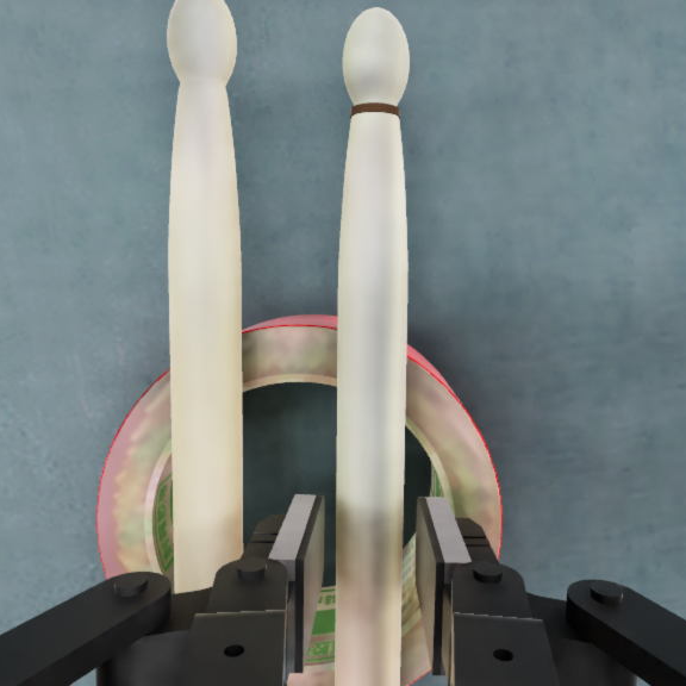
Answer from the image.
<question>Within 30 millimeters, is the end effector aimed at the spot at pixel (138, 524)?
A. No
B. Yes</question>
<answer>A. No</answer>
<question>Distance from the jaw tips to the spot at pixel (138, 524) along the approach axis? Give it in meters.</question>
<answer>0.015 meters</answer>
